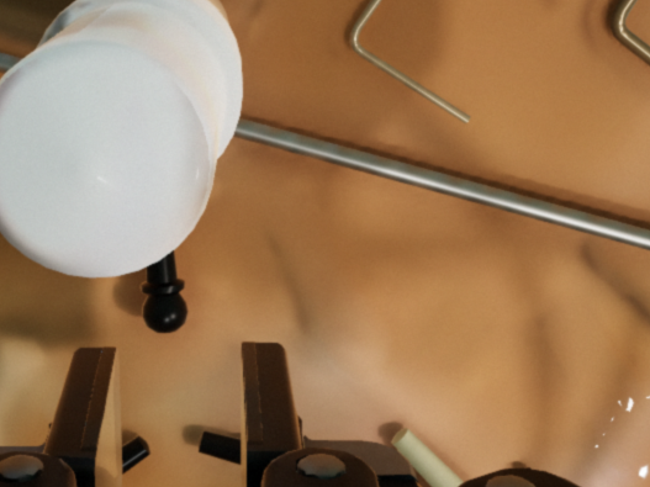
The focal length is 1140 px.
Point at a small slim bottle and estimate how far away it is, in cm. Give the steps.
Pixel: (85, 176)
Edges: (35, 49), (206, 204)
Apparent span = sqrt((206 - 35)^2 + (204 - 49)^2) = 231 px
True span ≈ 1.7 cm
Distance = focal length * true span / apparent span = 1140 * 1.7 / 231 = 8.4 cm
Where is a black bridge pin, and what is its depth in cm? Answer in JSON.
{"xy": [156, 312], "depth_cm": 18.5}
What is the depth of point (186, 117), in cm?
8.2
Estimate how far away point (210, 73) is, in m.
0.10
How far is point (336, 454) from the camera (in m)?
0.12
